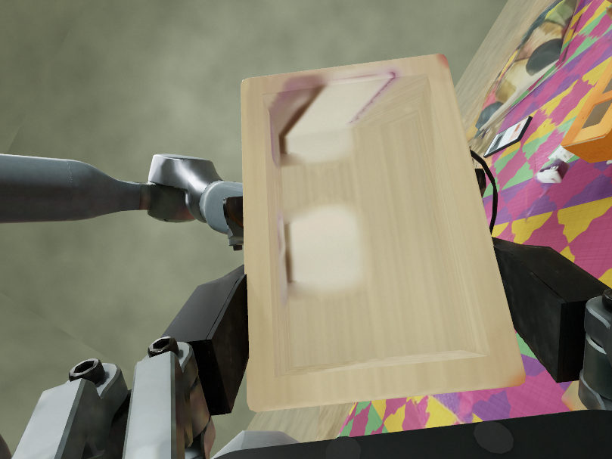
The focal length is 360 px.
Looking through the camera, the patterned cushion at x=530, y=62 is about 85.0 cm away.
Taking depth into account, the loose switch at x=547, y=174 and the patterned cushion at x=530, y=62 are 47.9 cm apart.
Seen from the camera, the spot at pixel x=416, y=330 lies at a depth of 12.9 cm.
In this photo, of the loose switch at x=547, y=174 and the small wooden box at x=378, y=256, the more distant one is the loose switch.
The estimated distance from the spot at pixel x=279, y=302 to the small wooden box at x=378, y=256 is 4.3 cm.
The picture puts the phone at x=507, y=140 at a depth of 83.3 cm.
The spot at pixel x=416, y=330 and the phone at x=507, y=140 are 87.7 cm apart.
